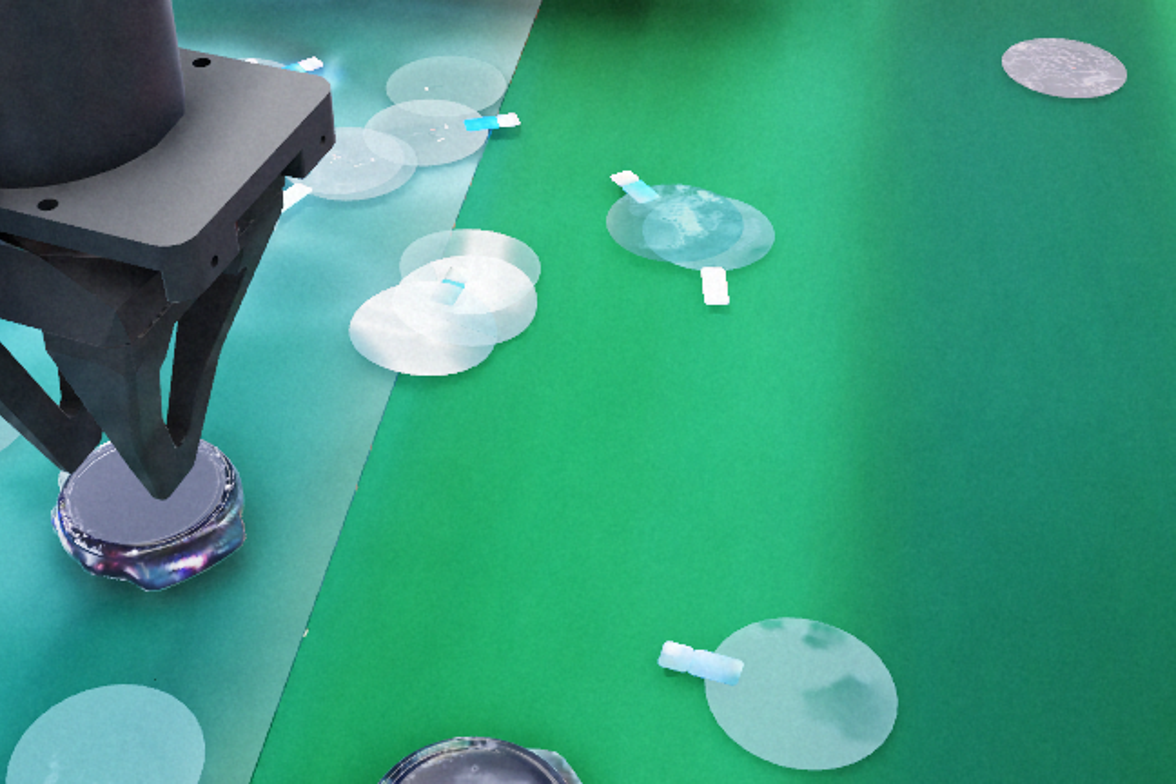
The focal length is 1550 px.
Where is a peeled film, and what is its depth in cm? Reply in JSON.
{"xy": [699, 211], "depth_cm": 50.4}
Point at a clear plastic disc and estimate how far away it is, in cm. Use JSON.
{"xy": [454, 242], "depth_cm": 49.7}
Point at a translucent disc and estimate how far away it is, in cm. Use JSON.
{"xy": [460, 307], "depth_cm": 47.0}
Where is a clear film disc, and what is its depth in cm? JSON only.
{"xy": [766, 688], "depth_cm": 36.1}
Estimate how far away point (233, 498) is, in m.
0.397
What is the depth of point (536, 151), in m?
0.541
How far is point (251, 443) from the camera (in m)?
0.429
